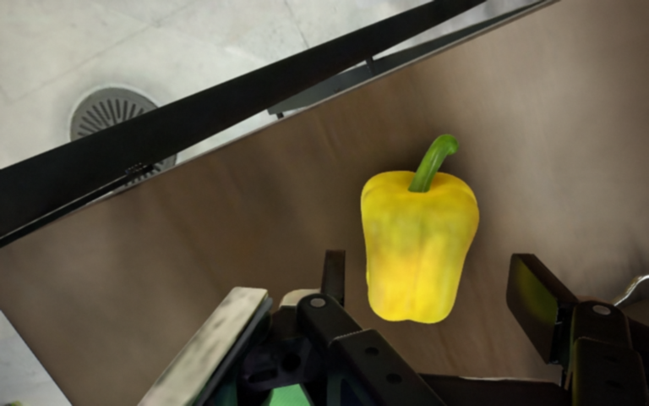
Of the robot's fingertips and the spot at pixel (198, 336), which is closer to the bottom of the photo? the spot at pixel (198, 336)
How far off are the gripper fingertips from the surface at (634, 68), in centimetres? around 11.5 centimetres
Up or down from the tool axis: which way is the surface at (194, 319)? down
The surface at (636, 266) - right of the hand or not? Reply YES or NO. YES
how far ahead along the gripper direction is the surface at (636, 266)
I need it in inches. around 1.3 inches
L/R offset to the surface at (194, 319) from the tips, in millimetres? 107 millimetres left
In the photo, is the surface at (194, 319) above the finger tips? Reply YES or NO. NO
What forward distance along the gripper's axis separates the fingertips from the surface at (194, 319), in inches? around 1.4 inches
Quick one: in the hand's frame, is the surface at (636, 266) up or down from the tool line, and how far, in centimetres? 1.2 centimetres down
